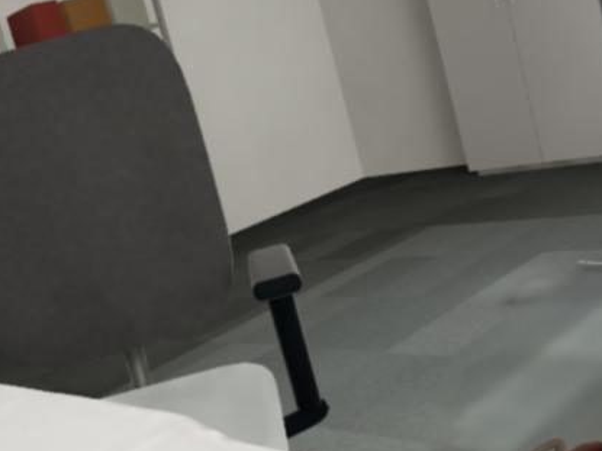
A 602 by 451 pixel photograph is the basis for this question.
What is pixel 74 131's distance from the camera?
157.3cm

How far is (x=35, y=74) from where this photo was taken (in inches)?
61.80

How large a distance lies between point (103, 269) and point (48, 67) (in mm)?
363

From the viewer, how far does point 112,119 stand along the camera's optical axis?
62.06 inches

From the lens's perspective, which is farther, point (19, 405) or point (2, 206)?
point (2, 206)

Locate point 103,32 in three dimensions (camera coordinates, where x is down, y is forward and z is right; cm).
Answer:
(-33.5, 157.5, -34.2)

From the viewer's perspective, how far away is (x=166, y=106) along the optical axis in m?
1.580

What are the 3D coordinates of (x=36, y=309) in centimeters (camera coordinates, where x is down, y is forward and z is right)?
(14.6, 157.2, -45.7)

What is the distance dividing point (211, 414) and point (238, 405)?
4.4 centimetres

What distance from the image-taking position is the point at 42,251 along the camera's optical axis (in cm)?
157.2

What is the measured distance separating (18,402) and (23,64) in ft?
2.870

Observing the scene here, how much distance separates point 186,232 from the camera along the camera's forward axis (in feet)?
5.194

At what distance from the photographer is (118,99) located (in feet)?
5.172

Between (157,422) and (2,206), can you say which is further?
(2,206)

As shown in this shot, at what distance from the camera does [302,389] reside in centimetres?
147.0

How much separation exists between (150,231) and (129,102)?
0.226 m

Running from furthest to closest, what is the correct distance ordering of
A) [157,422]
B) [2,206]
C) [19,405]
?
[2,206]
[19,405]
[157,422]

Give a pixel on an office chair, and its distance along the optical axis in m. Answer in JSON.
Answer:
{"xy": [55, 202], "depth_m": 1.572}
